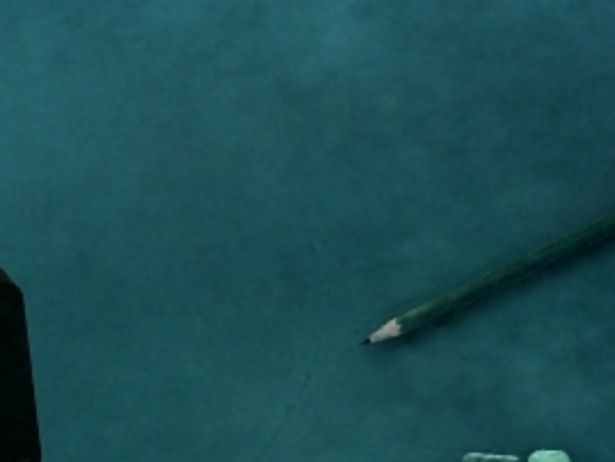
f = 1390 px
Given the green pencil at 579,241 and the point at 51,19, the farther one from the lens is the point at 51,19.
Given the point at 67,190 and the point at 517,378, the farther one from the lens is the point at 67,190.
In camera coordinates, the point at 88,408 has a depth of 528 millimeters.
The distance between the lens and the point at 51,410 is 529 millimeters.
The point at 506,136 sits 576 millimeters from the camera.
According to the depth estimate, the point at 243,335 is 537 millimeters from the camera.
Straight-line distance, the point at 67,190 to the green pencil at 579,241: 216 millimeters.
